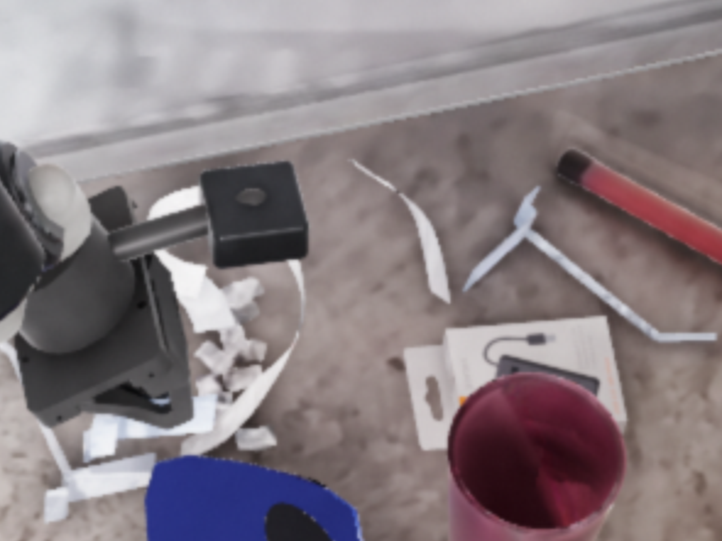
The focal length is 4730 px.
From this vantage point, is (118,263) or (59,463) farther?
(59,463)

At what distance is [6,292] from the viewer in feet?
6.189

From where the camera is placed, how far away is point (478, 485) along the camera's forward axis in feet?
7.232

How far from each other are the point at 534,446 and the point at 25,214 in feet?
1.146

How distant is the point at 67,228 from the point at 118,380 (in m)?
0.083

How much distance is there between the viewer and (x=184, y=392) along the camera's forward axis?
6.894 ft

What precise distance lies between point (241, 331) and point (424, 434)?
0.102m

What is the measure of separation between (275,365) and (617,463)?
21.4cm

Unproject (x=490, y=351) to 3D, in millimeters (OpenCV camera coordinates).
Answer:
(63, 39, 2296)

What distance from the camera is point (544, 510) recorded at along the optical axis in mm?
2224

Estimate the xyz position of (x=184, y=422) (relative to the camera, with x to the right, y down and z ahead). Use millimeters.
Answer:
(-79, 68, 2123)

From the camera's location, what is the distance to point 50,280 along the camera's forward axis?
200.2cm

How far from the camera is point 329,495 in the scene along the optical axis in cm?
219.7

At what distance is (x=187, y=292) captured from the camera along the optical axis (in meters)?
2.303

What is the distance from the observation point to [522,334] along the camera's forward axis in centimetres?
230.3
